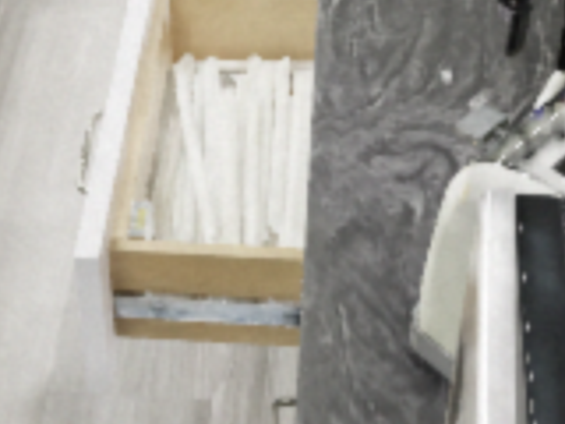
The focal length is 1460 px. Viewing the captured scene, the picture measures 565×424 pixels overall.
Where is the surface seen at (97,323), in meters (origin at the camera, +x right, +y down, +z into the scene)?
(-0.142, 0.085, 1.107)

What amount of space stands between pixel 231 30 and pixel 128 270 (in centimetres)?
34.1

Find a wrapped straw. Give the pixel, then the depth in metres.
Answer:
[231,107], 1.288 metres

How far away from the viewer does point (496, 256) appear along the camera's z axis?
51.4cm

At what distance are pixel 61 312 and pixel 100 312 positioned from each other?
1029mm

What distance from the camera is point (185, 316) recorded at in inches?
44.76

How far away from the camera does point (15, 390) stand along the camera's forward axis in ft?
6.572

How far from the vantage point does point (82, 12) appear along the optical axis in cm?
263.3

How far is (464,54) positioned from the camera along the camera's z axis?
116.0 centimetres

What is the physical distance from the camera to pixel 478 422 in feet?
1.521

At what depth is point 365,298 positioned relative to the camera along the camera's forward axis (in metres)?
0.968

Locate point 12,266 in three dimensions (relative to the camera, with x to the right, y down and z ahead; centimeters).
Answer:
(-40.5, 8.2, 217.2)

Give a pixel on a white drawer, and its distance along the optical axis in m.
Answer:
(128, 280), 1.117 m

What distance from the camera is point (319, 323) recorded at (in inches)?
37.47
